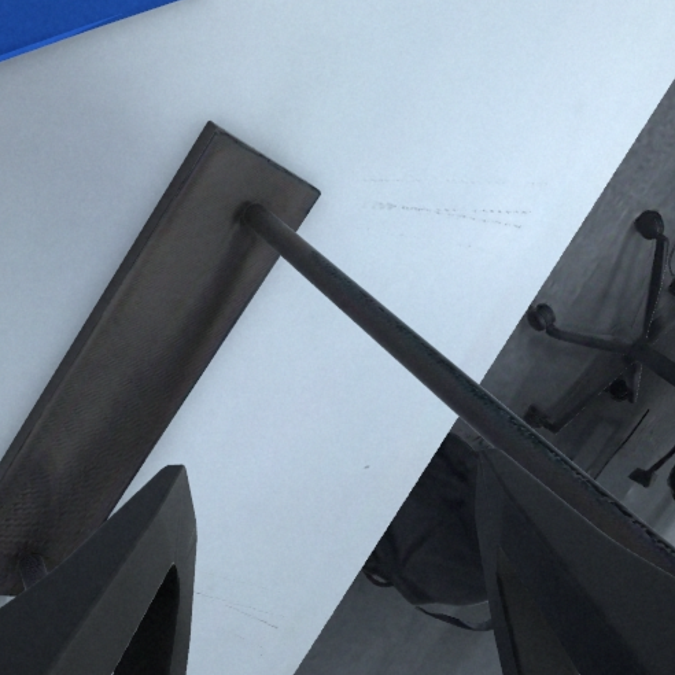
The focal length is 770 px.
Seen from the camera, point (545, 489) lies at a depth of 9.7 centimetres.
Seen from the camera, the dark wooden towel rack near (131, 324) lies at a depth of 45.1 centimetres.
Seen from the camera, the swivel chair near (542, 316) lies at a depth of 196.6 centimetres.
